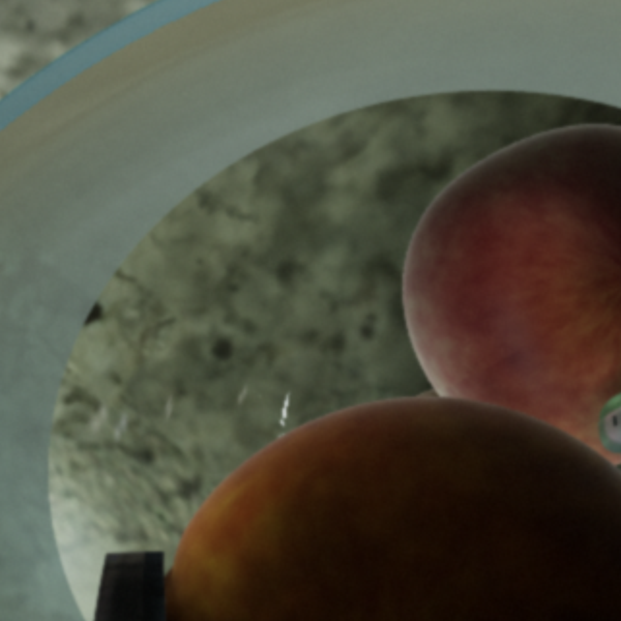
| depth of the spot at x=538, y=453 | 14.5 centimeters |
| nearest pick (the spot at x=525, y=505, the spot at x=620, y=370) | the spot at x=525, y=505 |
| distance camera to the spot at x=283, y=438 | 15.5 centimeters |
